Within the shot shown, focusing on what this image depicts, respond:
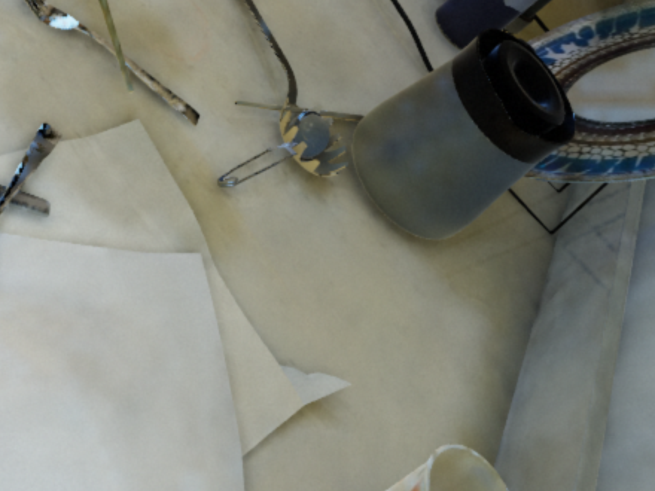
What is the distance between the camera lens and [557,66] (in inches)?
48.92

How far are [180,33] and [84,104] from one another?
0.171 meters

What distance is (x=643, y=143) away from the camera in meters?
1.030

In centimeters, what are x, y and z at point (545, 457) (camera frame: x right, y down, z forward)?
(18.2, 17.8, 86.2)

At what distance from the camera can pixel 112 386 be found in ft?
2.085

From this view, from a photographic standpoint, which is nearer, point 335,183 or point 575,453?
point 575,453

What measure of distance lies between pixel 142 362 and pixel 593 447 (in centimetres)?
38.9

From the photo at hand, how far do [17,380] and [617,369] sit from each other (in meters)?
0.566

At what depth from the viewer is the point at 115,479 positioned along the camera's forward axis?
1.871ft

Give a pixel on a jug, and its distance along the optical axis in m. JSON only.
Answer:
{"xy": [456, 136], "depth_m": 0.930}

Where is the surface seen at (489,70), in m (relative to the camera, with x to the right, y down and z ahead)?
(0.148, -0.161, 0.931)

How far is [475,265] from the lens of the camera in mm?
1067

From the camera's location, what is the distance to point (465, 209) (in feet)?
3.215

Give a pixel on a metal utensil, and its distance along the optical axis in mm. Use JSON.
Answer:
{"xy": [313, 136], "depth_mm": 926}

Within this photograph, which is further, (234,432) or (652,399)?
(652,399)

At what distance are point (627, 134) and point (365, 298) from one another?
1.134ft

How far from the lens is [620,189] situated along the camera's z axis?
118.5cm

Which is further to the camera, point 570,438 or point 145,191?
point 570,438

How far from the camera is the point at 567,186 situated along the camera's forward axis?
4.295 ft
